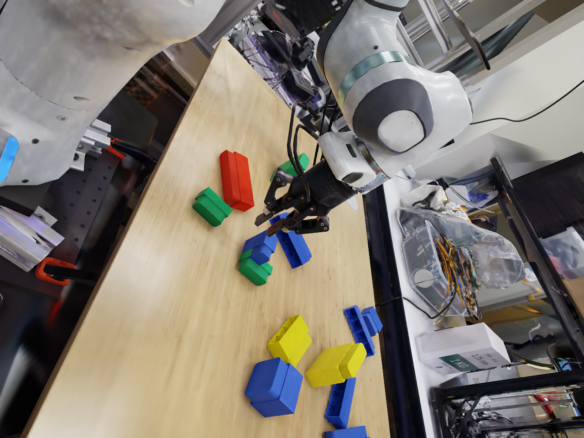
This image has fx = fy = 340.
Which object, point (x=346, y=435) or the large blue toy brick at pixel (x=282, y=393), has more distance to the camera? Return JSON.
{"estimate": "point (x=346, y=435)"}
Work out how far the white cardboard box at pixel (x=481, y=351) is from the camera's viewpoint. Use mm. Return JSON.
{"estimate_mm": 963}
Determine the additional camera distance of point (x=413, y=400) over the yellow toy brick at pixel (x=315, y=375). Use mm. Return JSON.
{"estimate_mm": 279}
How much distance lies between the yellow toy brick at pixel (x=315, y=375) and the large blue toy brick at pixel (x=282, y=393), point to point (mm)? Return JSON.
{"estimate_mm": 160}
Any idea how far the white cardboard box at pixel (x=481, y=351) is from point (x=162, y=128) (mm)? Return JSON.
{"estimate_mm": 1330}
